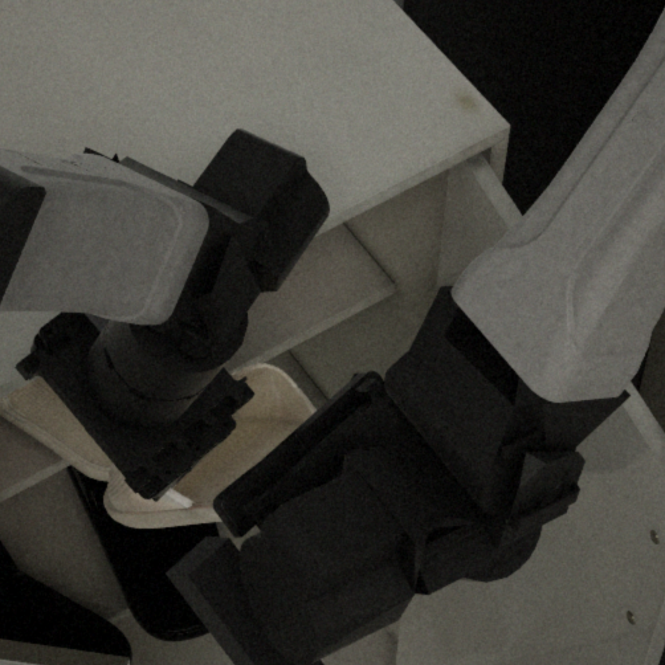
**Question:** The surface at (x=1, y=582) or the surface at (x=392, y=8): which one is nearer the camera?
**Answer:** the surface at (x=392, y=8)

**Question:** The surface at (x=553, y=416) or the surface at (x=138, y=575): which one is nearer the camera?
**Answer:** the surface at (x=553, y=416)

**Question:** The surface at (x=531, y=624) or the surface at (x=292, y=220): which one is nearer the camera?
**Answer:** the surface at (x=292, y=220)

**Question:** quick q: the surface at (x=436, y=190) under 0.6 meters from the cam?
**Answer:** no

**Question:** Can you estimate how far the surface at (x=292, y=220) is from the surface at (x=1, y=582) in meters?
**Answer:** 0.69 meters

**Question:** Please estimate how far the surface at (x=436, y=190) lies from the surface at (x=138, y=575). Answer in meters.
**Answer:** 0.43 meters

